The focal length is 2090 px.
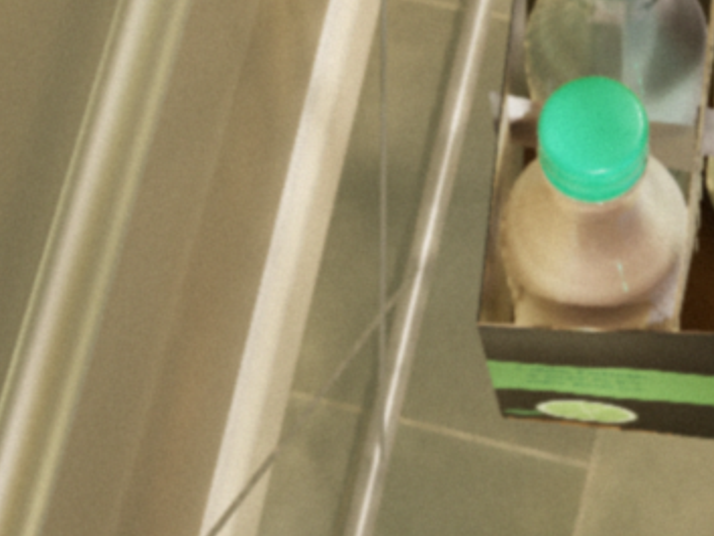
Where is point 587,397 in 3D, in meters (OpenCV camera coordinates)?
(0.065, 0.036, 0.585)

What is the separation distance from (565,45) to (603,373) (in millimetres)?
88

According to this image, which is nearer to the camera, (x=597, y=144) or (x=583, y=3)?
(x=597, y=144)

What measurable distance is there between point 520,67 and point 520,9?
0.091 feet

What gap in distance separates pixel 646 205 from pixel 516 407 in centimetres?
11.4

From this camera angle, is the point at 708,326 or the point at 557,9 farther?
the point at 708,326

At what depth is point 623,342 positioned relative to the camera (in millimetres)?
521

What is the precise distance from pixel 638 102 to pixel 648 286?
2.56 inches

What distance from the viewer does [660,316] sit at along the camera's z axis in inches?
21.43

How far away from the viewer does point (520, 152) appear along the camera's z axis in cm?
63.0

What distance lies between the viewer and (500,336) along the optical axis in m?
0.527

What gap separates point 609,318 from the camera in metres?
0.527

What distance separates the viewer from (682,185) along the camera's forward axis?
0.610 m

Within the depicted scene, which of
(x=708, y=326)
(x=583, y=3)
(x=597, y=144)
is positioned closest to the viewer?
(x=597, y=144)

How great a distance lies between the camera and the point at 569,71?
53.7cm

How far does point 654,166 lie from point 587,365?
57 millimetres

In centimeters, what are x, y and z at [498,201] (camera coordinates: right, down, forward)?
(3.7, -1.7, 54.6)

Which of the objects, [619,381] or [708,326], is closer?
[619,381]

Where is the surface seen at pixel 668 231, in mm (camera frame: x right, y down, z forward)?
(78, -9, 520)

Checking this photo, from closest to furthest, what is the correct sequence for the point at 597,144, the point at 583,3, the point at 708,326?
the point at 597,144, the point at 583,3, the point at 708,326

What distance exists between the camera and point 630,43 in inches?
20.65

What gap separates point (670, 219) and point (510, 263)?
1.66 inches

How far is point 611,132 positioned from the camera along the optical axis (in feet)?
1.541
